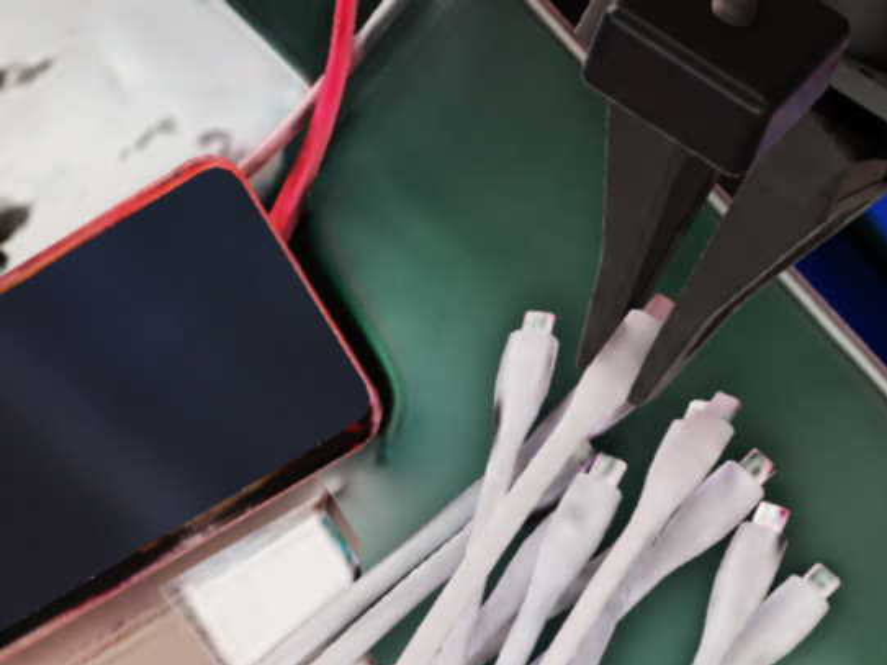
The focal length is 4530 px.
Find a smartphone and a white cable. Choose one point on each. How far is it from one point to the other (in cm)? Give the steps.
Smartphone: pixel (200, 398), depth ≈ 107.9 cm
White cable: pixel (573, 531), depth ≈ 107.1 cm
Offset in the image plane ≈ 9.4 cm
Depth offset = 107.9 - 107.1 = 0.8 cm
Total distance = √(offset in the image plane² + depth offset²) = √(9.4² + 0.8²) = 9.4 cm
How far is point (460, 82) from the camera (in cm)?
112.8
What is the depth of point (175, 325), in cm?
108.2
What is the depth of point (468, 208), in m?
1.116
